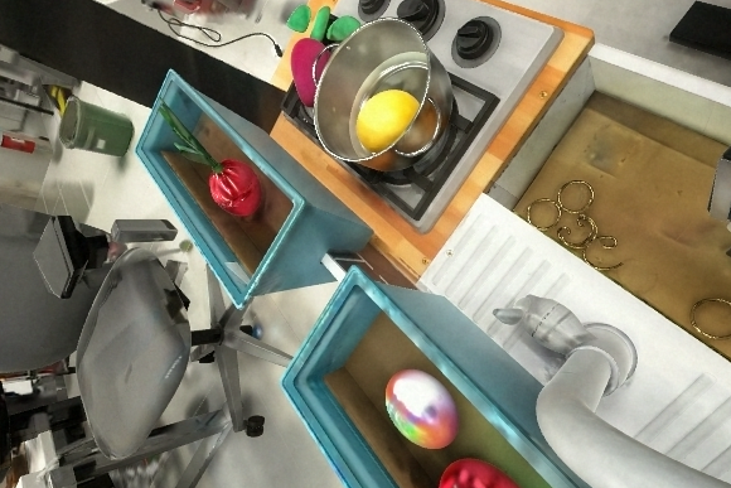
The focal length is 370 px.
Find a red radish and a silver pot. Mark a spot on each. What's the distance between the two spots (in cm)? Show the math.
Red radish: at (243, 199), depth ≈ 32.4 cm
Silver pot: at (407, 66), depth ≈ 37.9 cm
Gap across the image ≈ 20.5 cm
Depth gap = 37.9 − 32.4 = 5.5 cm
Distance = √(gap across the image² + depth gap²) = √(20.5² + 5.5²) = 21.2 cm
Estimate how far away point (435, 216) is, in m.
0.378
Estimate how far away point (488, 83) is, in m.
0.350
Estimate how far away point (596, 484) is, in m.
0.108
